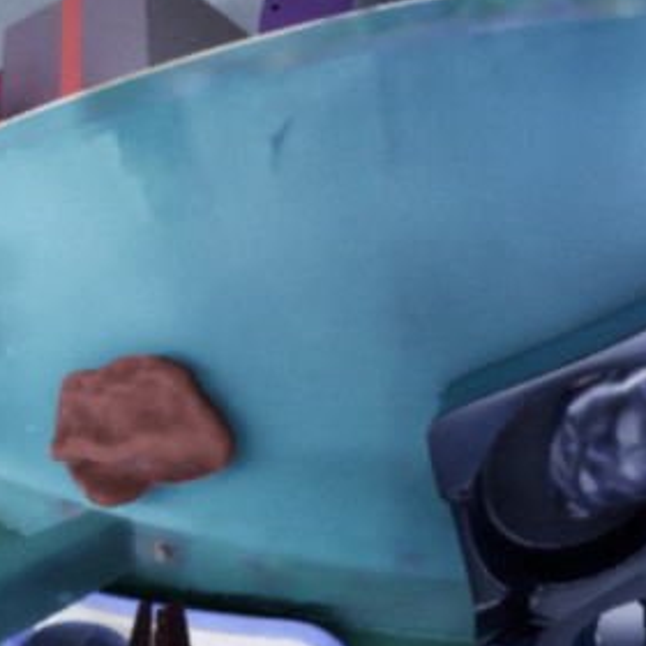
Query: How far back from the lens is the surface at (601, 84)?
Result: 0.231 m
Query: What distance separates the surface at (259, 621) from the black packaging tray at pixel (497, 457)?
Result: 0.161 m
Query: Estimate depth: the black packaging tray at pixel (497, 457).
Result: 0.233 m
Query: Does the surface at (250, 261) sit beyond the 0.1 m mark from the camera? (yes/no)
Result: yes
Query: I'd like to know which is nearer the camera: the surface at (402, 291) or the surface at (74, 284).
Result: the surface at (402, 291)
